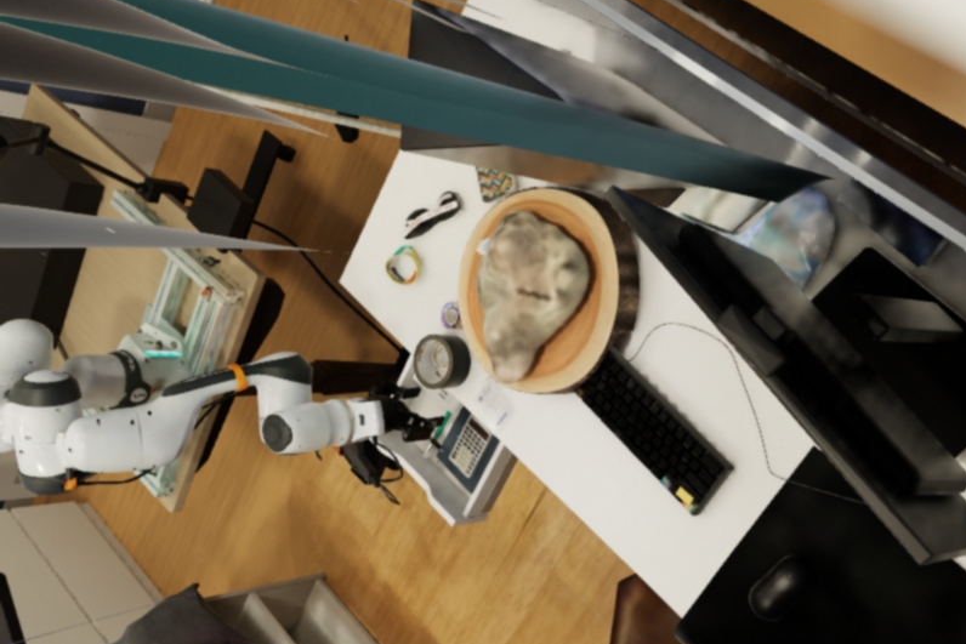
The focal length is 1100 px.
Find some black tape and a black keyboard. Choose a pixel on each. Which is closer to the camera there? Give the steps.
Black tape: at (454, 342), depth ≈ 195.8 cm
Black keyboard: at (609, 400), depth ≈ 177.0 cm
Comparison: 177.0 < 195.8
Answer: black keyboard
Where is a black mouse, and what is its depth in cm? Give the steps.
Pixel: (796, 585)
Opposite edges: (756, 614), (808, 562)
Apparent span = √((808 - 756)² + (614 - 562)²) = 74 px
True span ≈ 11.2 cm
Depth = focal length × true span / apparent span = 1100 × 11.2 / 74 = 166.5 cm
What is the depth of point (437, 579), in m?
3.065
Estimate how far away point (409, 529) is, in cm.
312.7
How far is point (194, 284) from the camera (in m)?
2.461
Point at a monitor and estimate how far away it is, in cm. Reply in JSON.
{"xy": [854, 389], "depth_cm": 121.7}
